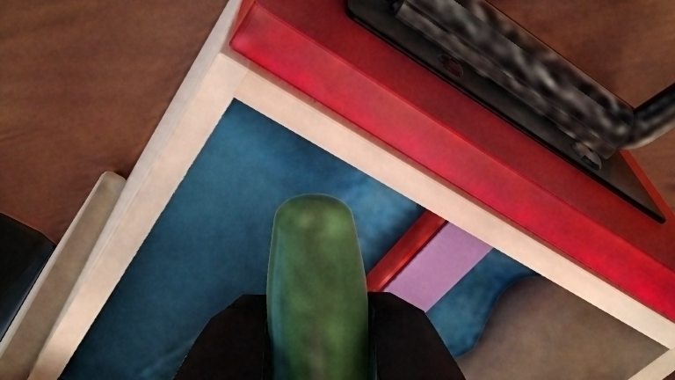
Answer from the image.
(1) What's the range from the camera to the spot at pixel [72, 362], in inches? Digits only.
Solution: 6.3
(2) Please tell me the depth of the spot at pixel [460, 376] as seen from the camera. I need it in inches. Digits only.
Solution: 4.4
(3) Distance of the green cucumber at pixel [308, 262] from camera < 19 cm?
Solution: yes
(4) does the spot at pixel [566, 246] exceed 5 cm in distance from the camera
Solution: yes
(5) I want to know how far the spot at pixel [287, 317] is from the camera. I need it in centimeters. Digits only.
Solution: 11.6
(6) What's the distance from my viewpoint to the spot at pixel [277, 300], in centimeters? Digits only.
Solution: 11.7
